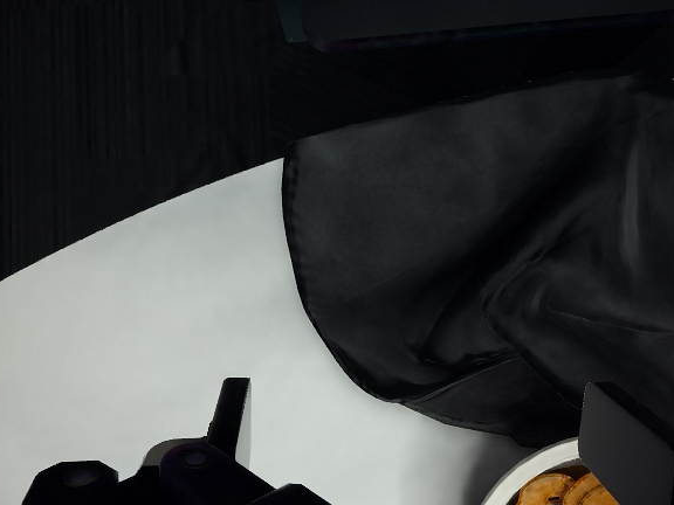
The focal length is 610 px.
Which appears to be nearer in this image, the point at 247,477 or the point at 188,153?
the point at 247,477

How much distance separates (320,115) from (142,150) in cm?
34.7

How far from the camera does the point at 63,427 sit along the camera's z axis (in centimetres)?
38.1

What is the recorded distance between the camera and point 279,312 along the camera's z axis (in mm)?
383

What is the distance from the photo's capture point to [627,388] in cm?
36.8

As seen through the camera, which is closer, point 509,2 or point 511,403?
point 509,2

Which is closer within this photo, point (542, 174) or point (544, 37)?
point (542, 174)

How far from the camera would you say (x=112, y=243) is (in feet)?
1.277

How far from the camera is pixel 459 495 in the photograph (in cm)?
37.2

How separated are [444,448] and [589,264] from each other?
14.1 centimetres

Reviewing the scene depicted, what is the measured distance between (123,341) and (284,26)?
256 millimetres

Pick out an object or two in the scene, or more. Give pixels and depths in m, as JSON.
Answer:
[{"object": "black cloth", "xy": [496, 285], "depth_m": 0.374}]

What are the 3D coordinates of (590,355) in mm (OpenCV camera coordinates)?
(149, 61, 370)

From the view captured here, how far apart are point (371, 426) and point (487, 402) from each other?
0.233 feet

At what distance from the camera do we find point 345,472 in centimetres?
37.5

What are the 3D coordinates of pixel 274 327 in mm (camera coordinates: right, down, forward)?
(-40, 48, 383)

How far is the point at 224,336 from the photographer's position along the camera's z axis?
383 mm

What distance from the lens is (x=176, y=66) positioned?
3.812 feet
